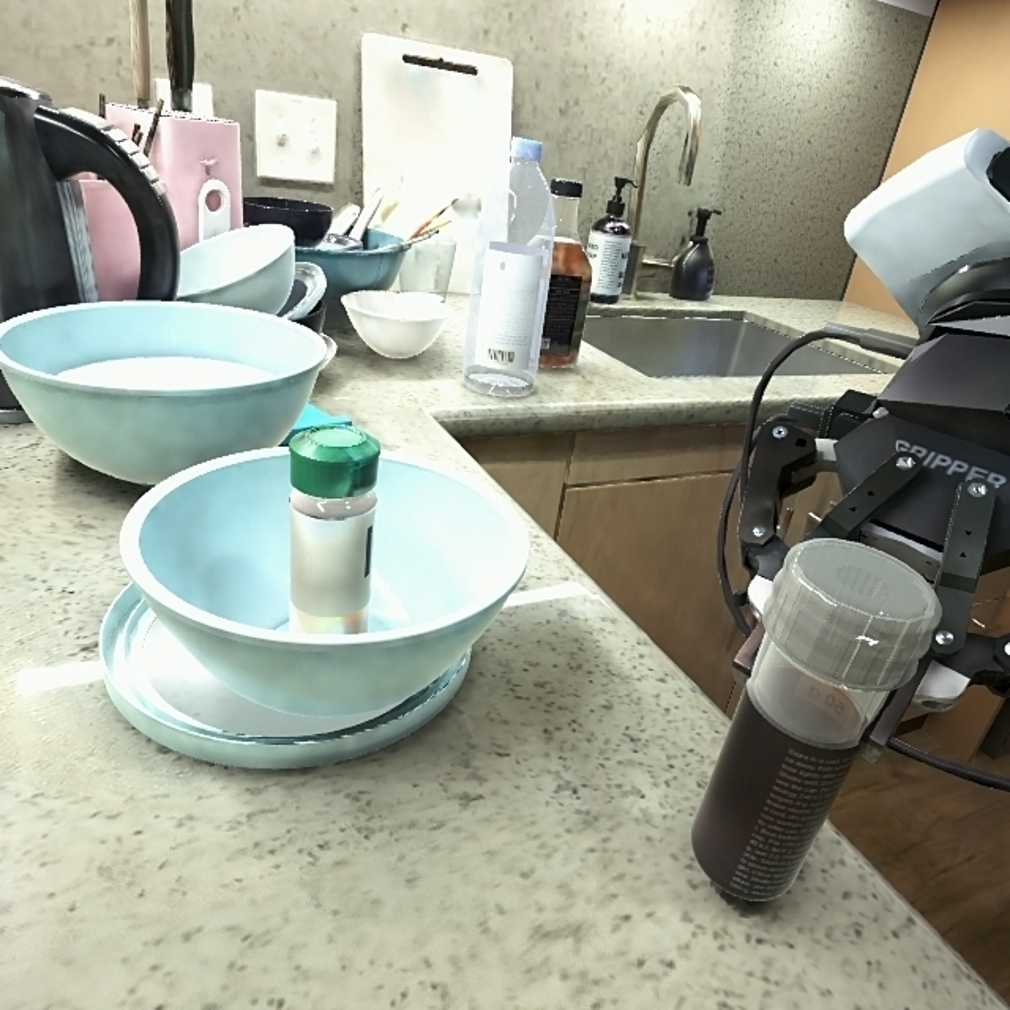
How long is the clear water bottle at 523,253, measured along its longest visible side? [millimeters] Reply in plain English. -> Tip to tip, the clear water bottle at 523,253 measures about 234 mm.
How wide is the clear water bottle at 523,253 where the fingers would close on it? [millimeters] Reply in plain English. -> The width across the clear water bottle at 523,253 works out to 80 mm.
